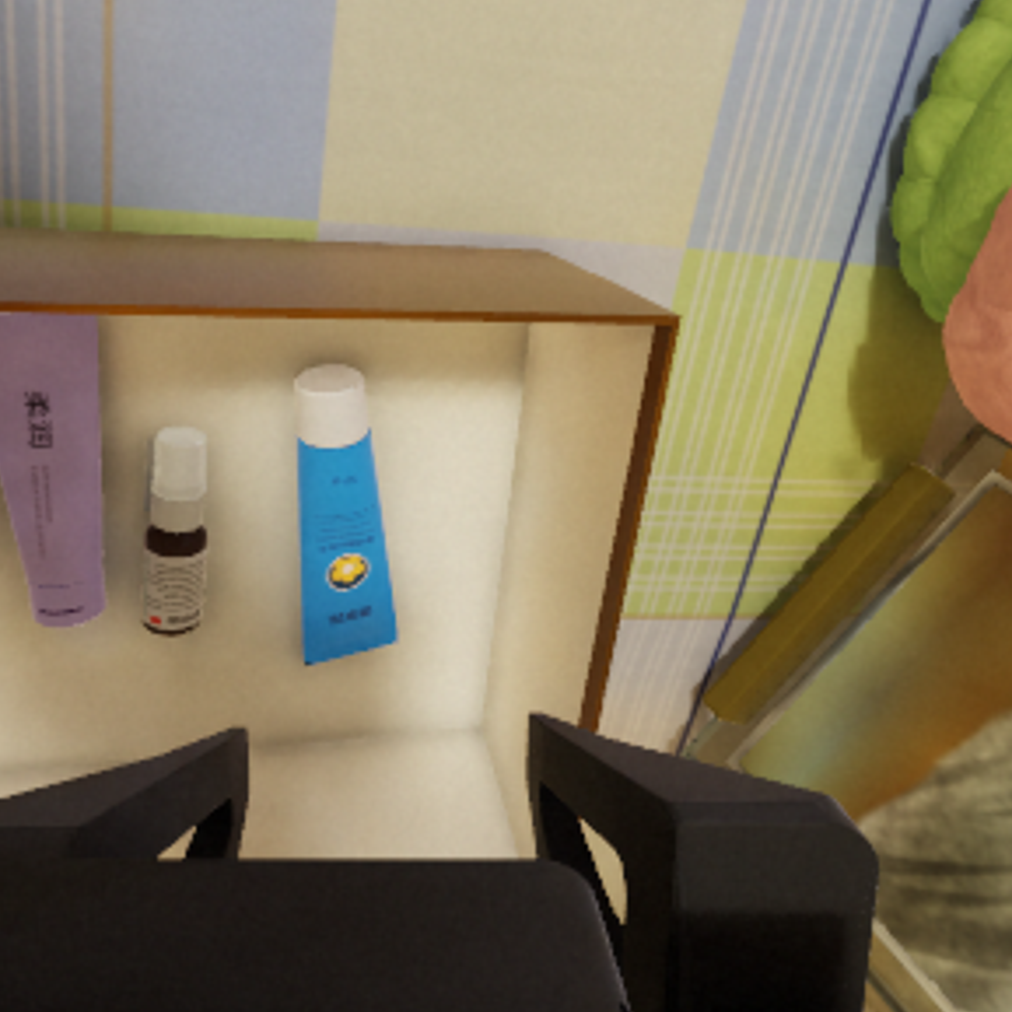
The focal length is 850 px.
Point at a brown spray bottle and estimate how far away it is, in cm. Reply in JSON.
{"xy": [166, 558], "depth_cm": 33.1}
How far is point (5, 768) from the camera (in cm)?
38.8
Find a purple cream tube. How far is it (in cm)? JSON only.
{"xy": [61, 541], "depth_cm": 31.8}
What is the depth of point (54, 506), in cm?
31.5
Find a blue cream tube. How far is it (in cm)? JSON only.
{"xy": [341, 481], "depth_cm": 32.9}
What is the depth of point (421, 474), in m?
0.365
